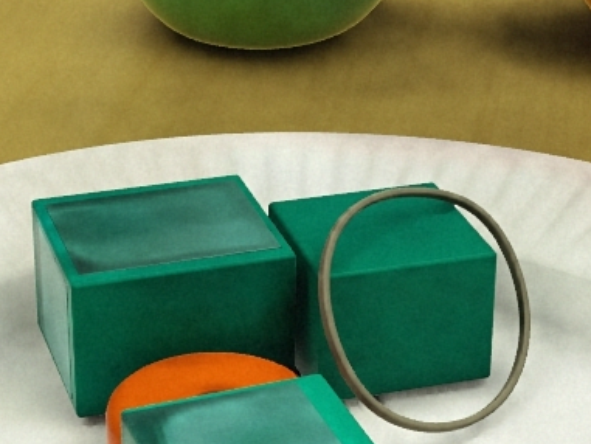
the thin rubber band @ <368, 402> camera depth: 33.6 centimeters.
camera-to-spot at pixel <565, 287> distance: 38.3 centimeters.
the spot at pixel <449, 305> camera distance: 35.4 centimeters.
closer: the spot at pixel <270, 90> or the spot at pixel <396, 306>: The spot at pixel <396, 306>.
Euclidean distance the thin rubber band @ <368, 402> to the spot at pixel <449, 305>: 2.8 centimeters.
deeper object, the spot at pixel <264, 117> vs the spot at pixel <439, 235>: The spot at pixel <264, 117>.
